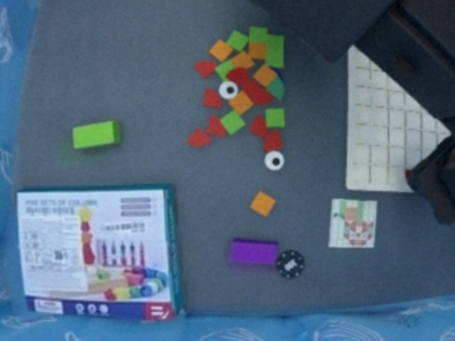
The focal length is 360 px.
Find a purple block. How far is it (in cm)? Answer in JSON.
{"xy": [260, 249], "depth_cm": 44.9}
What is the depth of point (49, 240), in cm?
39.1
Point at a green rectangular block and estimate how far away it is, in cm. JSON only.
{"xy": [85, 133], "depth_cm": 41.5}
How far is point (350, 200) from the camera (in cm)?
48.6
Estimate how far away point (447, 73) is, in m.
0.216
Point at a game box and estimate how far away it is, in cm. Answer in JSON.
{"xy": [65, 244], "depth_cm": 39.4}
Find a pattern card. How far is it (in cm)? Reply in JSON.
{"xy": [343, 233], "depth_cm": 47.9}
